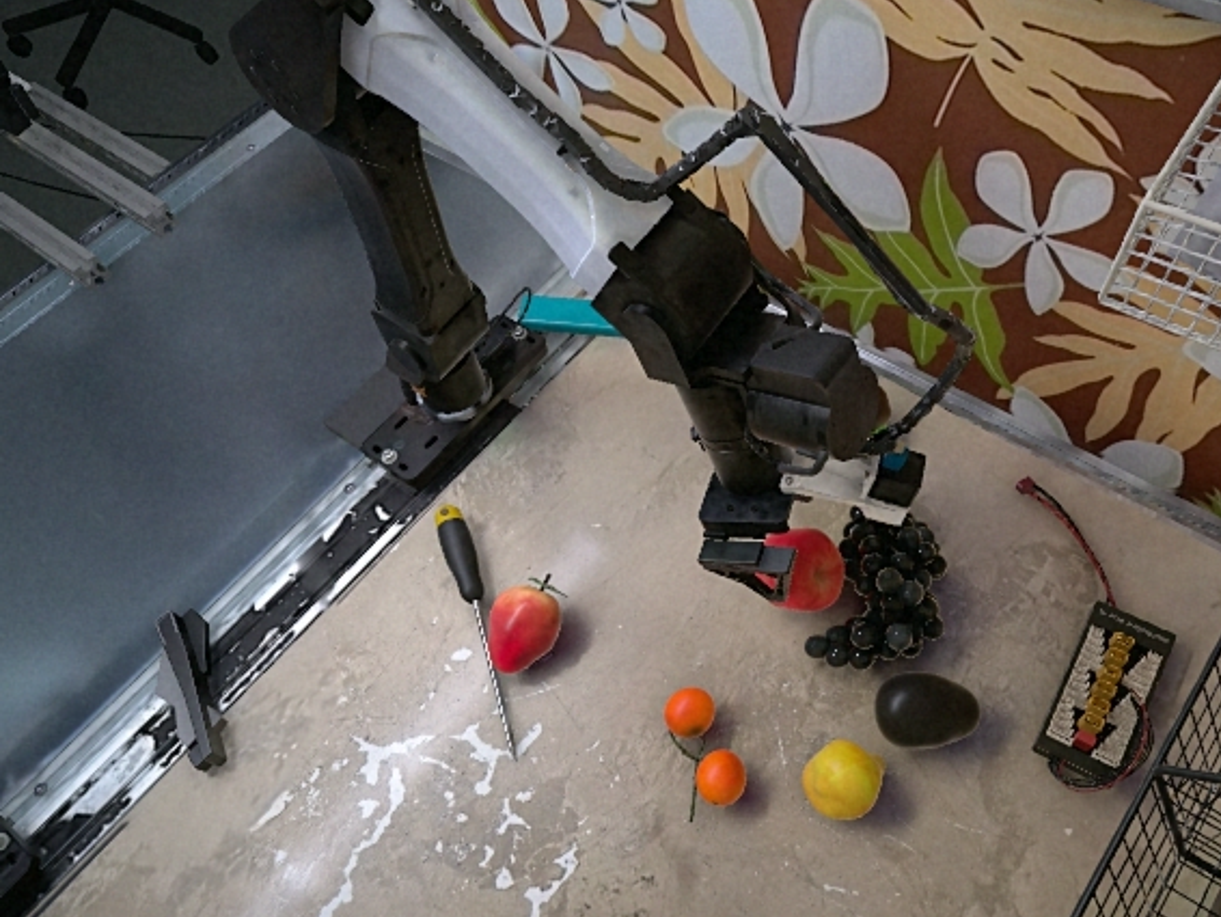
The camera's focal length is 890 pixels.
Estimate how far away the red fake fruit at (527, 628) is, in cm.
72.4
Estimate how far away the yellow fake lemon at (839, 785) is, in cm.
68.2
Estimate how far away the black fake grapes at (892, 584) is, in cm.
76.4
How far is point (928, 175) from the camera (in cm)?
71.3
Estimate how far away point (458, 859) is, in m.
0.682
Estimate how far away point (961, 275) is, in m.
0.774
